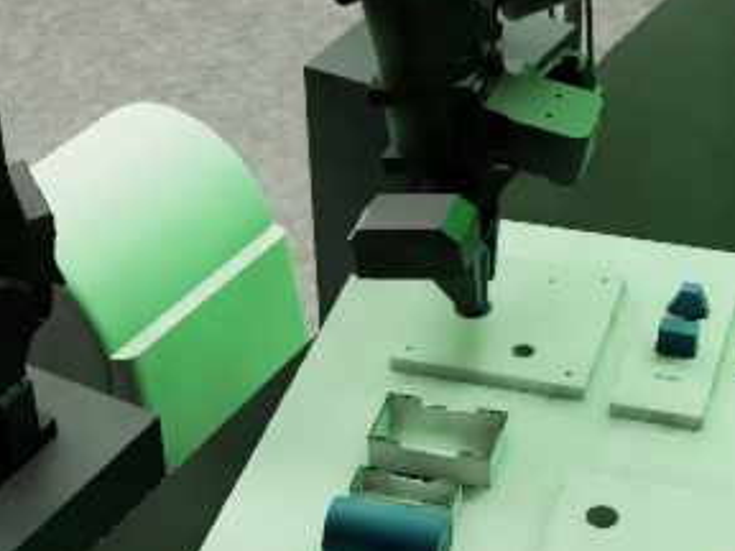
The distance from the camera to the thick blue cylinder seen at [381, 526] comes out to 1.00 metres.
The point at [486, 539] lies at roughly 1.03 metres from the camera.
Measured in 3D, the distance from the thick blue cylinder seen at [381, 526] to the point at [236, 386] is 0.37 metres.
The point at [144, 131] appears at a camera distance of 1.36 metres.
The distance from the camera to the point at [236, 386] is 1.35 metres.
The depth of the point at [116, 225] is 1.29 metres.
Seen from the camera, the point at [677, 228] lies at a depth of 1.26 metres.
